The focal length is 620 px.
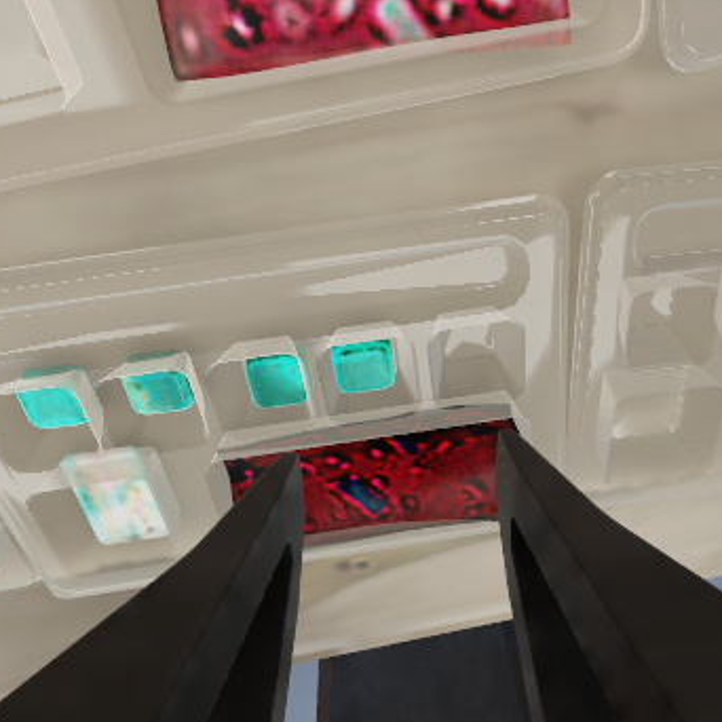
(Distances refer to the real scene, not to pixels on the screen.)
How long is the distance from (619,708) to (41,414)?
151 millimetres

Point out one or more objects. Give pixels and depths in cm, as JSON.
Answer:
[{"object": "clear tray", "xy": [3, 328], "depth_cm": 14.9}]

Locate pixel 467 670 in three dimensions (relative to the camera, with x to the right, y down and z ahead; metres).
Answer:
(0.061, 0.171, 0.365)

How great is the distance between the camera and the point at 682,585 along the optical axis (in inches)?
2.42

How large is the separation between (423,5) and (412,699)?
1.157 ft

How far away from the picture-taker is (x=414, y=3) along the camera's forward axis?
114mm

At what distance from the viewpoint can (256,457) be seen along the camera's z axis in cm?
17.2

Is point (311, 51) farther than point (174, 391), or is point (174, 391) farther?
point (174, 391)

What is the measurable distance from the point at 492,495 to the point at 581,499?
0.334 feet

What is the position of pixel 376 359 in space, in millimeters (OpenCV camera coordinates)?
(4, -1, 159)

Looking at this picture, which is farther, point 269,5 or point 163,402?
point 163,402

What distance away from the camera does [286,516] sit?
10.0 cm

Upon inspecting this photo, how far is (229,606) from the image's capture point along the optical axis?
0.240 ft

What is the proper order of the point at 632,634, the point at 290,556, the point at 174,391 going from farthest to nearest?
1. the point at 174,391
2. the point at 290,556
3. the point at 632,634

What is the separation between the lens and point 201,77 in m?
0.123

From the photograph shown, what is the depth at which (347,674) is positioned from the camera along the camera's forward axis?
0.380 meters

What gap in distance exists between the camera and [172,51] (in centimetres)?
12.1

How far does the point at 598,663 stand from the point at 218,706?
56 mm
